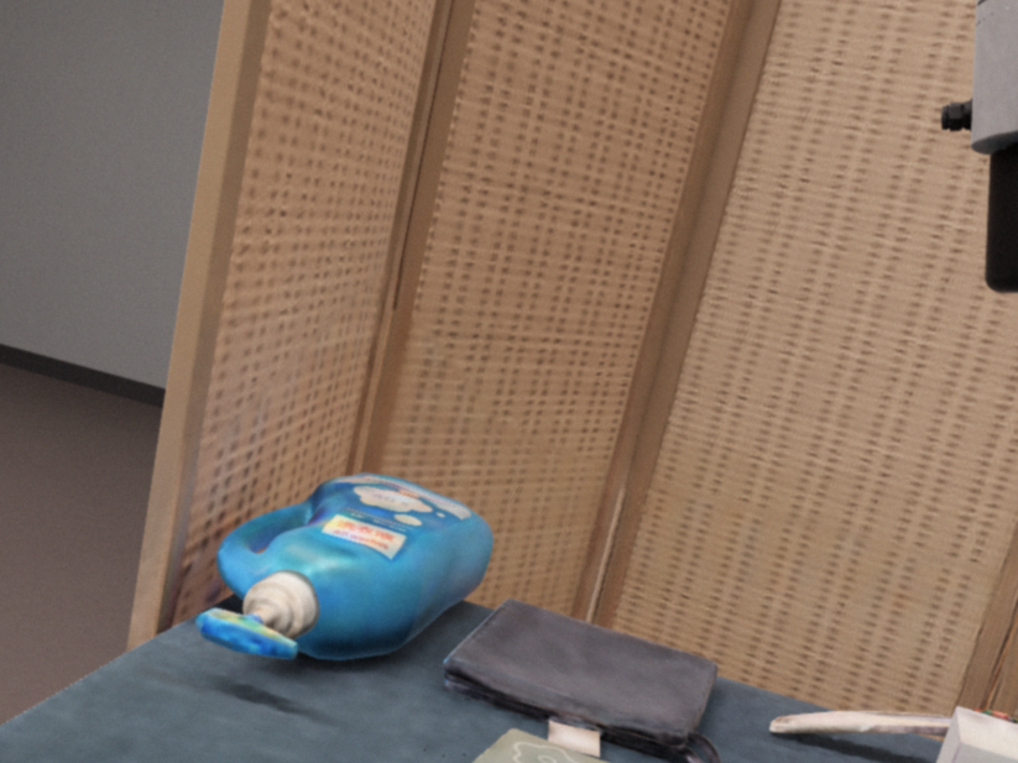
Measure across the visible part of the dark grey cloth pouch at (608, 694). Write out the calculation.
Real span ~ 15.0 cm
Edge pixels: (456, 647), (699, 722)
Apparent span = sqrt((699 - 456)**2 + (722 - 647)**2) = 254 px
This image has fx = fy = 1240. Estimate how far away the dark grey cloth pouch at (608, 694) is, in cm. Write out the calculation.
Distance = focal length * real span / apparent span = 1240 * 15.0 / 254 = 73.2 cm
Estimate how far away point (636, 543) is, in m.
1.636
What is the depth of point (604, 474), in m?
1.597
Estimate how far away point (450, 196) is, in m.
1.201
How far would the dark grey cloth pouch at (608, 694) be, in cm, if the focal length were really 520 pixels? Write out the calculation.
Distance = focal length * real span / apparent span = 520 * 15.0 / 254 = 30.7 cm
